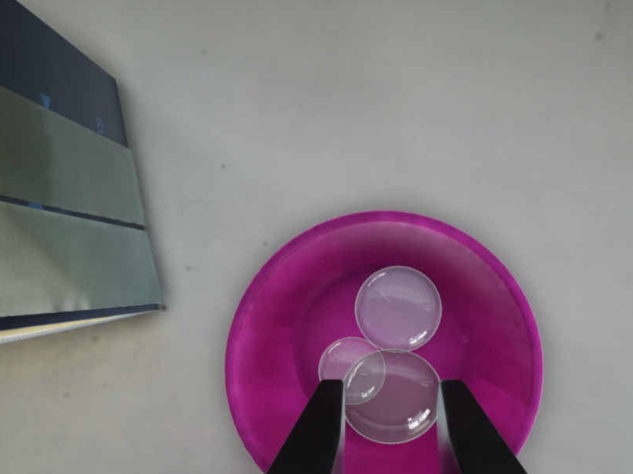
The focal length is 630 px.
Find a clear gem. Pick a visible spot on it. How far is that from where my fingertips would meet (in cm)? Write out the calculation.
Where the fingertips would meet: pixel (382, 398), depth ≈ 11.5 cm
Clear gem: pixel (404, 409), depth ≈ 10.8 cm
Forward = object depth − fingertip depth = 10.8 − 11.5 = -0.7 cm
Right of the fingertips ≈ 0.4 cm
Down from the fingertips ≈ 0.0 cm
Straight-line distance = √(forward² + right² + down²) = √((-0.7)² + 0.4² + 0.0²) = 0.8 cm
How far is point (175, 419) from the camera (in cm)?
15.2
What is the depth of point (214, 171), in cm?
15.2
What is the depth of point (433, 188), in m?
0.151
